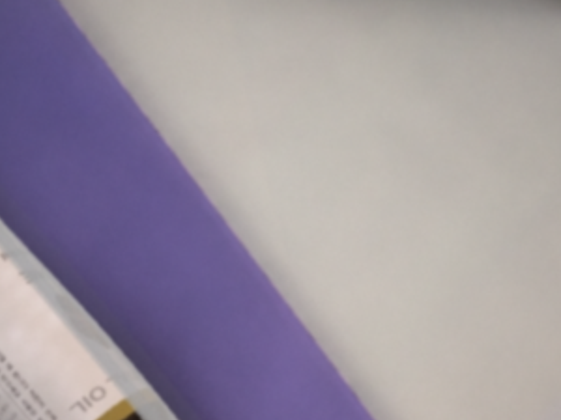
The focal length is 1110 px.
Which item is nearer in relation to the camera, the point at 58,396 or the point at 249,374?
the point at 58,396

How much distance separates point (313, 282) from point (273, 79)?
0.037 m

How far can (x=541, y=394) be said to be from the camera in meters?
0.186

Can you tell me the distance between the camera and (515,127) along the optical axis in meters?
0.192

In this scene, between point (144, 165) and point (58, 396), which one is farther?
point (144, 165)

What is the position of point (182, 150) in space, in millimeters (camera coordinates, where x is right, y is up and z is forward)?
(-18, 11, 204)

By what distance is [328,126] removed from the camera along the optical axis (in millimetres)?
198

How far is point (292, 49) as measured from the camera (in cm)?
20.1

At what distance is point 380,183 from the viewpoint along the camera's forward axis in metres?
0.195

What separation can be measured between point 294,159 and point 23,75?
55 mm

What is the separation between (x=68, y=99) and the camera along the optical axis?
207 millimetres

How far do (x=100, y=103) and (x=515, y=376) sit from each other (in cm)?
8.8

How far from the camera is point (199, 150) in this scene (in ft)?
0.666

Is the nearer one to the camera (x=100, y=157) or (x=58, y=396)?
(x=58, y=396)

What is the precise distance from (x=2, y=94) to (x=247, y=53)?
48 mm

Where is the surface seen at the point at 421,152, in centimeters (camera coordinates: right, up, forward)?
(2.4, 1.0, 19.5)

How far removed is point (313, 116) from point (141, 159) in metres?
0.032

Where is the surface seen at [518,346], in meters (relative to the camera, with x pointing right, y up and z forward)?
(0.039, -0.023, 0.188)

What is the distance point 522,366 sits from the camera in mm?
188

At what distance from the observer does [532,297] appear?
0.188 meters
